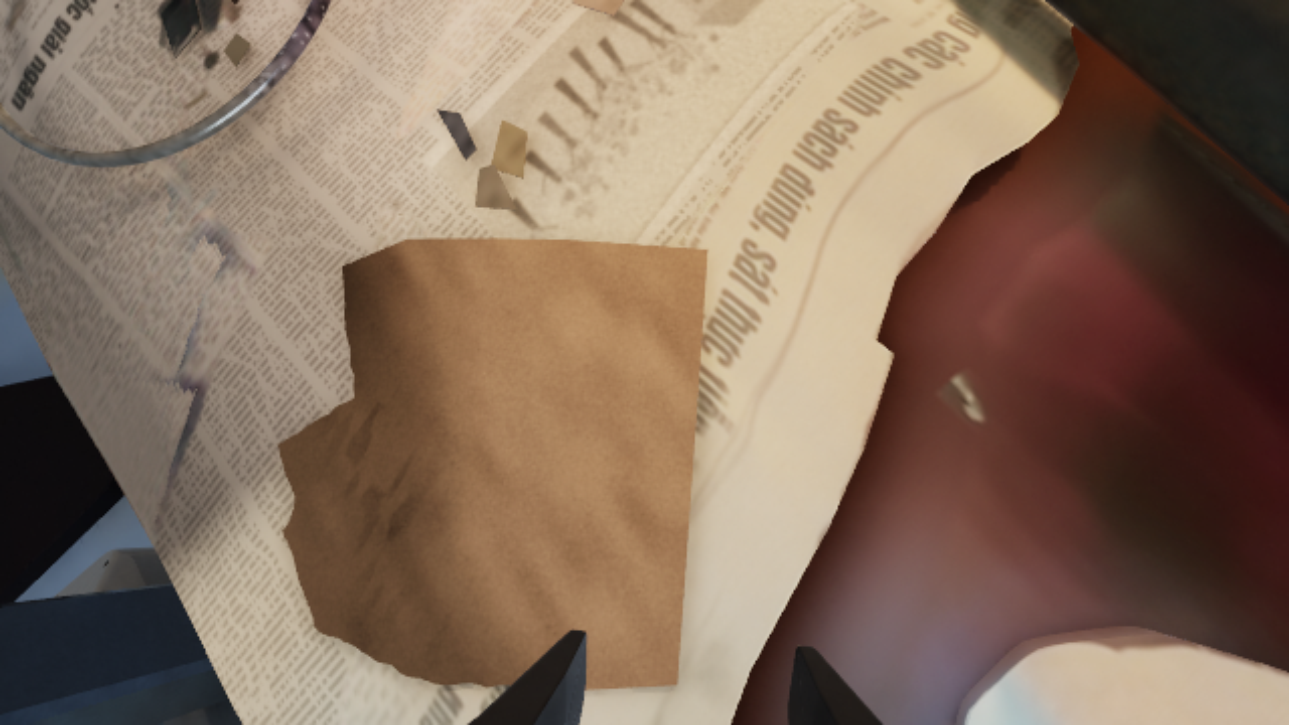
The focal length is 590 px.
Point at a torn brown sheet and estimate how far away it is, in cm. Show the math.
Position in the image: (554, 518)
Edges: (470, 682), (500, 238)
Apparent size = √((500 − 470)² + (682 − 238)²) = 445 px
Physical size ≈ 16.0 cm
Depth = focal length × physical size / apparent size = 590 × 16.0 / 445 = 21.2 cm
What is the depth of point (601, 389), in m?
0.21
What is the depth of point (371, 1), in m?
0.28
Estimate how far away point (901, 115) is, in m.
0.21
